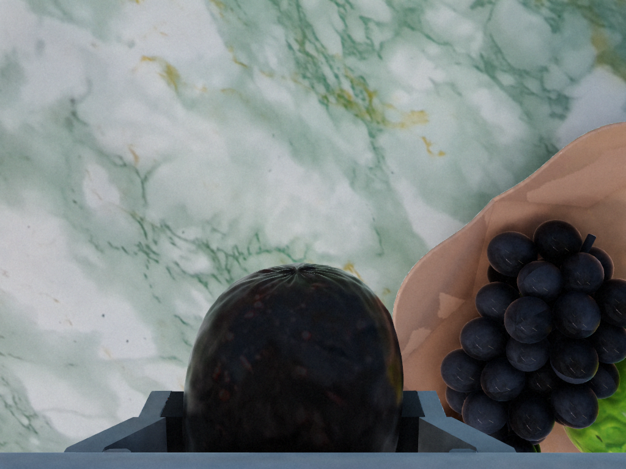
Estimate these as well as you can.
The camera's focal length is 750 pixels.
Q1. Does the gap between the lens and the dark grapes seen at (540, 349) exceed 20 inches?
a: No b: Yes
A1. a: No

Q2. Report the depth value at the spot at pixel (99, 319).
a: 23.0 inches b: 14.9 inches
A2. b: 14.9 inches

Q3. Compute the depth of the spot at pixel (55, 53) in camera coordinates.
a: 8.4 inches b: 13.8 inches
A3. b: 13.8 inches

Q4. Guess how far the spot at pixel (299, 112) is from the lens.
a: 9.0 inches b: 14.0 inches c: 21.7 inches
A4. b: 14.0 inches

Q5. I want the depth gap: how far behind the spot at pixel (330, 320) is the spot at pixel (200, 213)?
a: 5.8 inches b: 8.4 inches
A5. b: 8.4 inches

Q6. Tell me if the spot at pixel (260, 178) is nearer to the camera than 6.6 inches.
a: Yes b: No
A6. b: No

